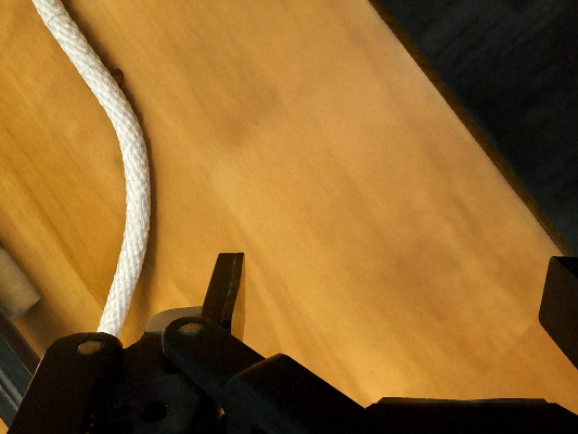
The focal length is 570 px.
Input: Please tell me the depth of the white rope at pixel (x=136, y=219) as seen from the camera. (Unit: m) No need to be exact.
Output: 0.37
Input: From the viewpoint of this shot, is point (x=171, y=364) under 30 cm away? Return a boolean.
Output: true
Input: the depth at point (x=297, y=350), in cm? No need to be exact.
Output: 36
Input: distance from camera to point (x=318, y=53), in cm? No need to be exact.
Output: 30
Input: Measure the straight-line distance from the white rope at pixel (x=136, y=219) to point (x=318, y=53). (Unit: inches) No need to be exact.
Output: 6
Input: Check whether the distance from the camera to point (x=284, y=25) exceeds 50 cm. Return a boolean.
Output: false
